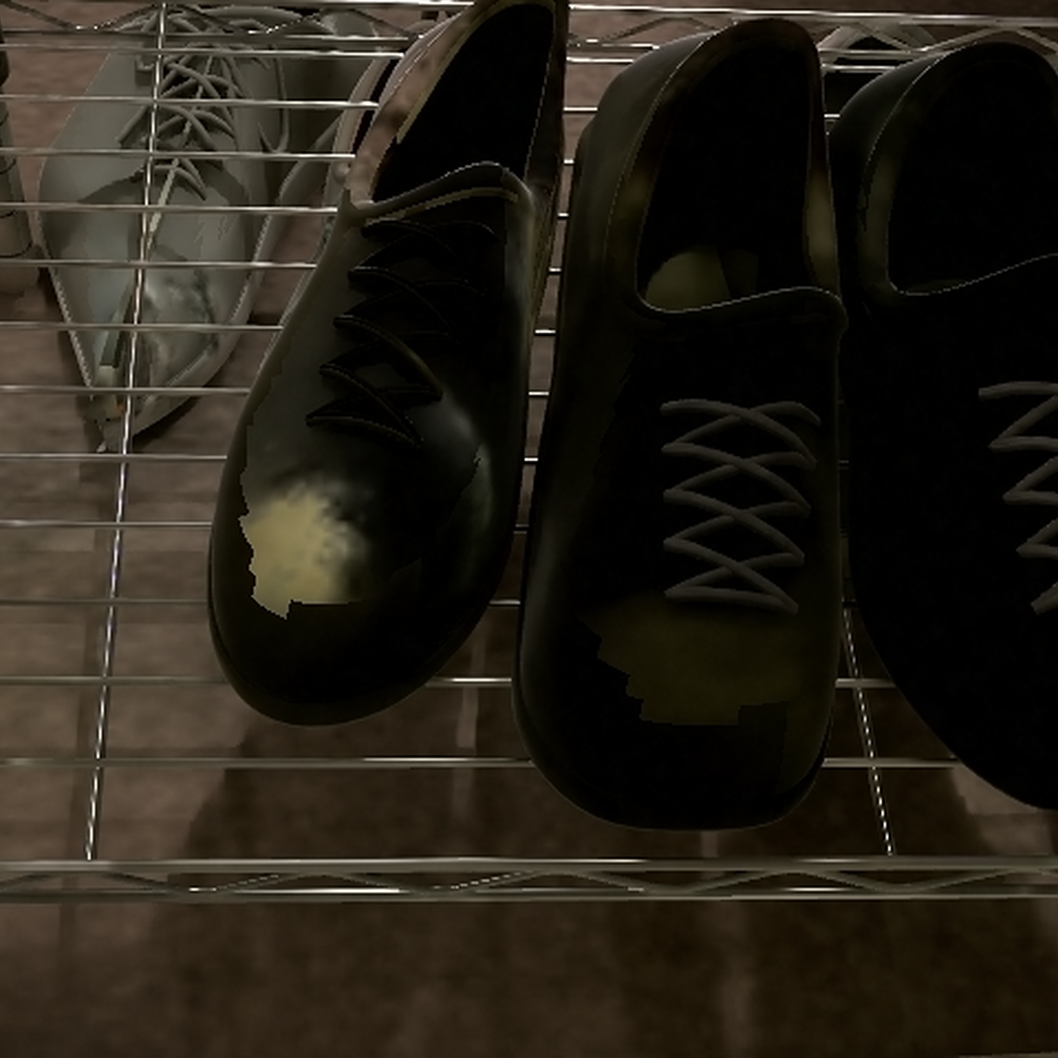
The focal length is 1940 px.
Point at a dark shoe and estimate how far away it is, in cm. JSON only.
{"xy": [360, 369], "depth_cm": 58.8}
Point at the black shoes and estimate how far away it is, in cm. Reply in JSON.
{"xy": [706, 146], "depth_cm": 72.2}
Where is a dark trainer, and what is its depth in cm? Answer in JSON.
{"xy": [988, 422], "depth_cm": 58.5}
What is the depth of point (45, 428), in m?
0.86
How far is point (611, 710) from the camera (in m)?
0.52
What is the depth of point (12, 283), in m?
0.91
